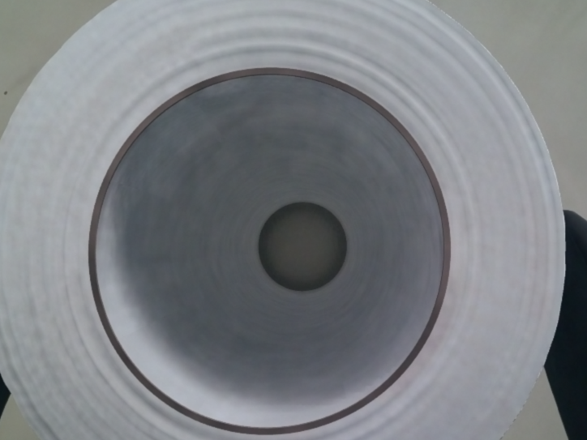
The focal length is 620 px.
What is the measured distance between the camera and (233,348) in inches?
5.10

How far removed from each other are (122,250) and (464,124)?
5.3 centimetres

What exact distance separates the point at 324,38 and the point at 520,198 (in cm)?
3.4

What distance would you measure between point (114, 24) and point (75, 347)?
0.143ft

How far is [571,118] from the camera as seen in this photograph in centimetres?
32.8

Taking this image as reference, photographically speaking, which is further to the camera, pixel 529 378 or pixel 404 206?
pixel 404 206

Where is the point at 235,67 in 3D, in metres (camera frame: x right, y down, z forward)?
(-0.008, -0.020, 0.084)

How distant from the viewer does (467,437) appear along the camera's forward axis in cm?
8.1

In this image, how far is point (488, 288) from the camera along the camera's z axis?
82 mm

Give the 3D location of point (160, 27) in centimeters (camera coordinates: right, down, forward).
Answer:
(-1.8, -2.6, 8.4)

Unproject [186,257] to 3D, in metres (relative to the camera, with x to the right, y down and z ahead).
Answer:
(-0.025, 0.009, 0.144)

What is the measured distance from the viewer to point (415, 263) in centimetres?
10.5

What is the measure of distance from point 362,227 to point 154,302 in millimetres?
118

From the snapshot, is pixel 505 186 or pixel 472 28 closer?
pixel 505 186

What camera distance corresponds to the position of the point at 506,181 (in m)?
0.08

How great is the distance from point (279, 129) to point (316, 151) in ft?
0.08

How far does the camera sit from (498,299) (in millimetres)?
82

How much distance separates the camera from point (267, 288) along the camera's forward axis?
276mm

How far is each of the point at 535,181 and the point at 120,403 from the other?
0.205 feet

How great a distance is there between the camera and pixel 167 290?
0.391ft

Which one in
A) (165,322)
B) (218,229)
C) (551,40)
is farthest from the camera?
(551,40)

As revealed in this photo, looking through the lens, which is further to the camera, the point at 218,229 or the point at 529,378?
the point at 218,229

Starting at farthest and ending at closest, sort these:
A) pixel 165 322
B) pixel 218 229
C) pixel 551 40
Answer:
pixel 551 40
pixel 218 229
pixel 165 322
